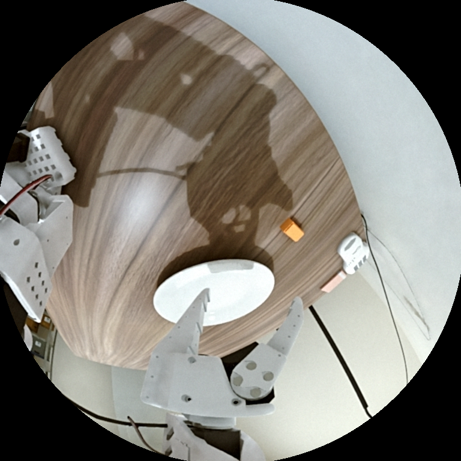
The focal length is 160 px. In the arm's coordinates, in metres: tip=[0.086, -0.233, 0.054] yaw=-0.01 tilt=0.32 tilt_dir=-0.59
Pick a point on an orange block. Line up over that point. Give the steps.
Orange block: pixel (292, 230)
Spot straight below the gripper: (215, 247)
Offset right in the picture ≈ 0.088 m
Offset up in the picture ≈ 0.014 m
Picture right, in the arm's axes = (cos(yaw), sin(yaw)) = (cos(-0.01), sin(-0.01)) = (1.000, -0.010)
Picture up, in the arm's axes = (-sin(yaw), cos(yaw)) = (0.010, 1.000)
Move = offset right × picture right + offset up × picture up = 0.088 × (1.000, -0.010) + 0.014 × (0.010, 1.000) = (0.088, 0.013) m
Goal = tip + move = (0.086, -0.233) + (0.088, 0.013) = (0.174, -0.220) m
Length of the move = √(0.088² + 0.013²) = 0.089 m
Lined up to begin with (within 0.02 m)? 0.089 ≥ 0.02, so no
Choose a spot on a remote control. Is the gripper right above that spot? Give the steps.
Remote control: pixel (357, 256)
Spot straight below the gripper: (215, 247)
Offset right in the picture ≈ 0.311 m
Offset up in the picture ≈ -0.098 m
Picture right, in the arm's axes = (cos(yaw), sin(yaw)) = (cos(-0.01), sin(-0.01)) = (1.000, -0.010)
Picture up, in the arm's axes = (-sin(yaw), cos(yaw)) = (0.010, 1.000)
Move = offset right × picture right + offset up × picture up = 0.311 × (1.000, -0.010) + (-0.098) × (0.010, 1.000) = (0.310, -0.101) m
Goal = tip + move = (0.086, -0.233) + (0.310, -0.101) = (0.396, -0.334) m
Length of the move = √(0.310² + (-0.101)²) = 0.326 m
Lined up (within 0.02 m)? 0.326 ≥ 0.02, so no
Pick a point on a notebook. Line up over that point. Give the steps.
Notebook: pixel (332, 284)
Spot straight below the gripper: (215, 247)
Offset right in the picture ≈ 0.308 m
Offset up in the picture ≈ -0.221 m
Picture right, in the arm's axes = (cos(yaw), sin(yaw)) = (cos(-0.01), sin(-0.01)) = (1.000, -0.010)
Picture up, in the arm's axes = (-sin(yaw), cos(yaw)) = (0.010, 1.000)
Move = offset right × picture right + offset up × picture up = 0.308 × (1.000, -0.010) + (-0.221) × (0.010, 1.000) = (0.306, -0.224) m
Goal = tip + move = (0.086, -0.233) + (0.306, -0.224) = (0.392, -0.457) m
Length of the move = √(0.306² + (-0.224)²) = 0.379 m
Lined up to begin with (within 0.02 m)? 0.379 ≥ 0.02, so no
